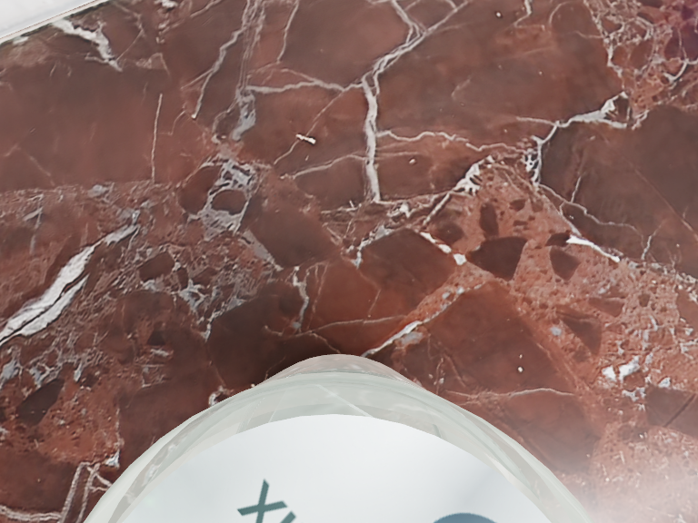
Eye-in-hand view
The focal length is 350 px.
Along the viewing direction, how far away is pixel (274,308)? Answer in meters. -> 0.18 m
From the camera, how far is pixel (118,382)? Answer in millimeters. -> 174 mm
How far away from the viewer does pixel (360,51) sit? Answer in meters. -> 0.22 m
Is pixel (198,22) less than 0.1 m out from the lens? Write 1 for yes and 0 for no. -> 0
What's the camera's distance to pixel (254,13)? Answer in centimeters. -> 23 cm
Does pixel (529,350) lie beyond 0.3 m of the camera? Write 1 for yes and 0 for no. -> 0
